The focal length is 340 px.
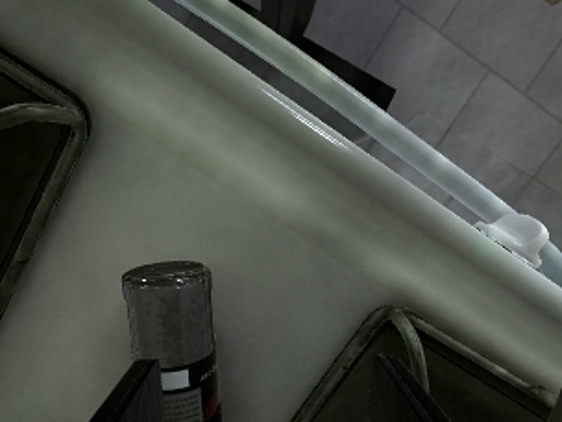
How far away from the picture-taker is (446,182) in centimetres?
33.0

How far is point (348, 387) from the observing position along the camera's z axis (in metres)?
0.20

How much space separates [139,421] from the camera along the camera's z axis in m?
0.07

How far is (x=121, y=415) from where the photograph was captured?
58 mm
